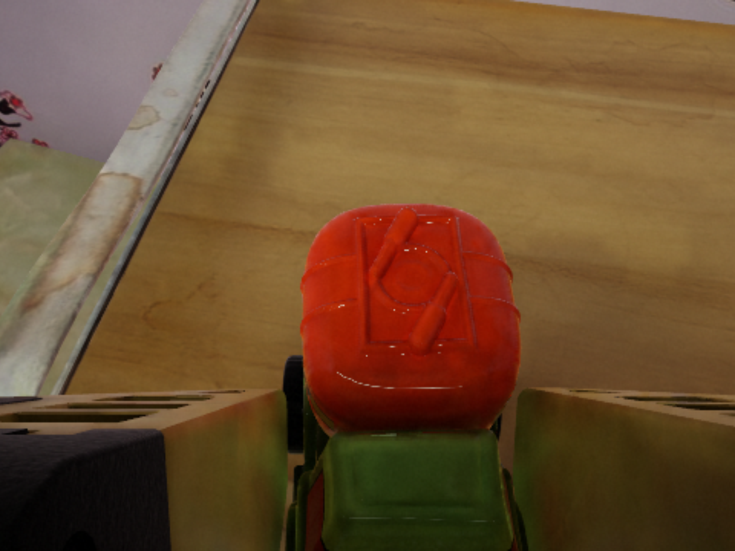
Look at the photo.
Input: what's the gap in depth from the spot at (x=622, y=544) to the spot at (x=293, y=173)
Use millimeters.
Output: 140 millimetres
Input: How far is the spot at (x=199, y=308) located from the spot at (x=671, y=274) in millimeters?
Output: 106 millimetres
Input: I need to know: is the spot at (x=671, y=274) nearer the camera than the spot at (x=385, y=407) is? Yes or no?
Output: no
Input: Of the two, the spot at (x=369, y=283) and the spot at (x=277, y=262), which one is farther back?
Output: the spot at (x=277, y=262)
Input: What's the depth of the spot at (x=199, y=308) in this frame in millimeters?
Output: 176 millimetres
Input: how far is it the spot at (x=293, y=173) to the spot at (x=277, y=262)
Use millimeters.
Output: 32 millimetres
